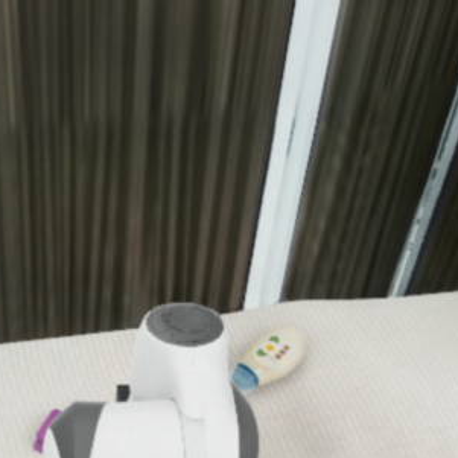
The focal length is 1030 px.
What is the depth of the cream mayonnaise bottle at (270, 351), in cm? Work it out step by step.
Physical span ≈ 7.2 cm
Endpoints: (259, 337), (287, 372)
Span in the image = sqrt((287 - 259)^2 + (372 - 337)^2) = 45 px
Depth = focal length * physical span / span in the image = 1030 * 7.2 / 45 = 164.8 cm
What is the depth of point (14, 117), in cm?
171.6
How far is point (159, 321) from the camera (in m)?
0.90
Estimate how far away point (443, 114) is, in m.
2.26
